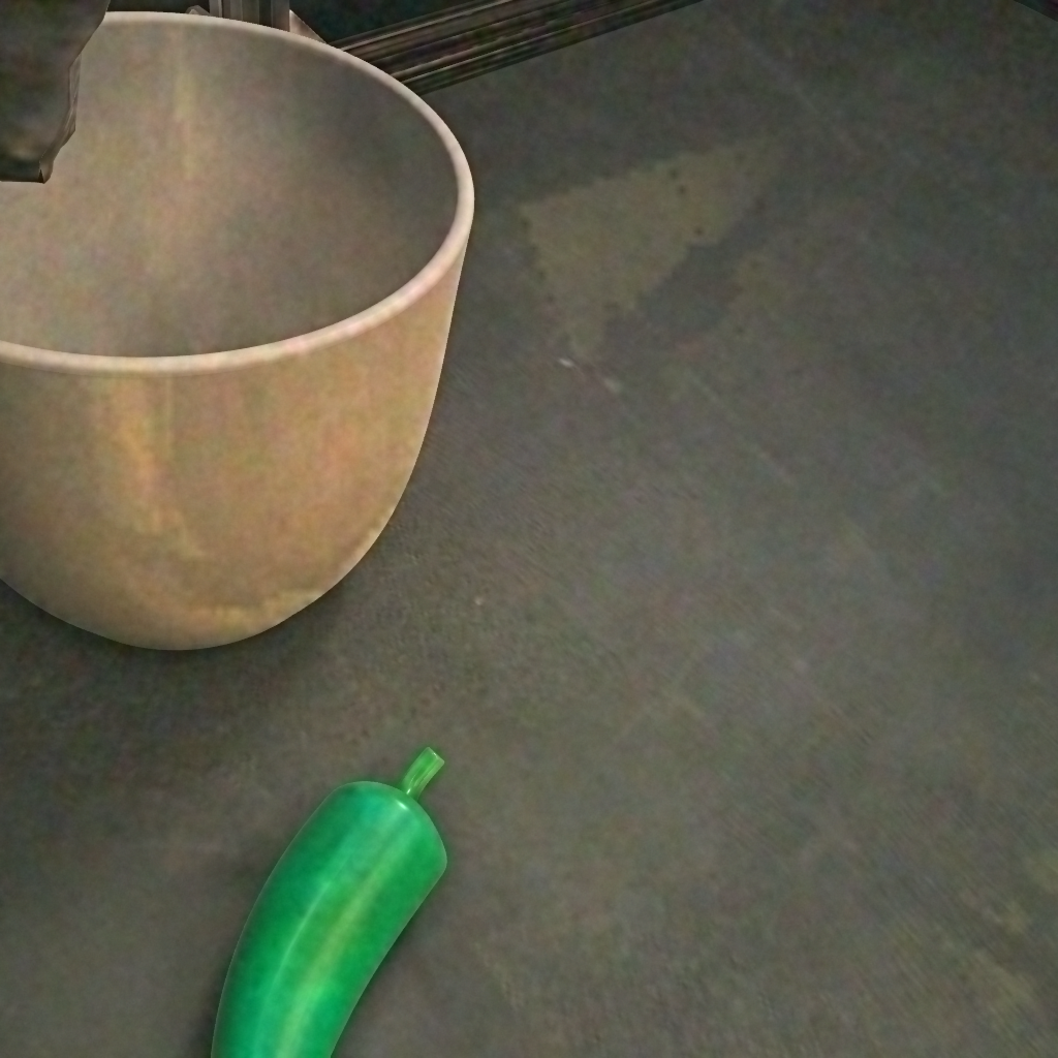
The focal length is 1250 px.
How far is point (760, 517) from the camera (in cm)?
35.9
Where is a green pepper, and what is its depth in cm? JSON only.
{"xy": [362, 890], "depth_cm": 23.6}
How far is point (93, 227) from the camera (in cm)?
30.8
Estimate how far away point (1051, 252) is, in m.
0.479
